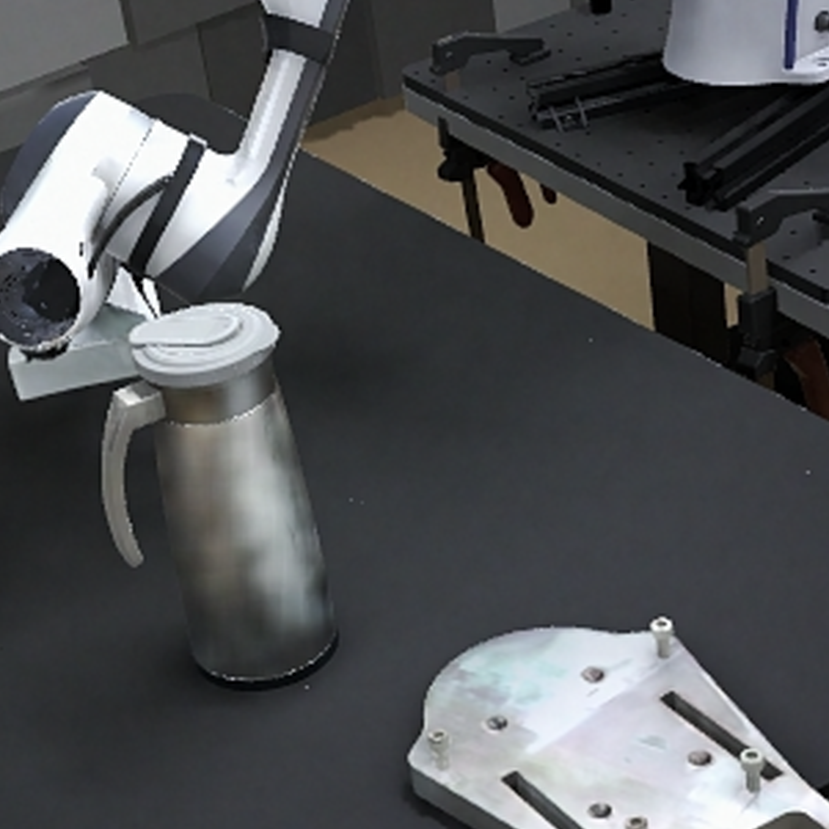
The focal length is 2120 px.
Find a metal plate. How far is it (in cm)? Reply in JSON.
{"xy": [637, 720], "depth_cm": 122.6}
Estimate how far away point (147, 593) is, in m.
1.478
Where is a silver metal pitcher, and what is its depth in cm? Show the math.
Position in the image: (229, 582)
Edge pixels: (124, 556), (310, 509)
Apparent size = √((310 - 124)² + (556 - 509)²) = 192 px
Actual size ≈ 12.0 cm
Distance = focal length · actual size / apparent size = 2120 · 12.0 / 192 = 132.5 cm
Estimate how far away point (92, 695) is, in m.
1.388
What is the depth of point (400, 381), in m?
1.661
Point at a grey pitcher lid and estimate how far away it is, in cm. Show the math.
Position in the image: (202, 331)
Edge pixels: (135, 362), (275, 327)
Apparent size = √((275 - 135)² + (362 - 327)²) = 144 px
Actual size ≈ 8.7 cm
Distance = focal length · actual size / apparent size = 2120 · 8.7 / 144 = 128.1 cm
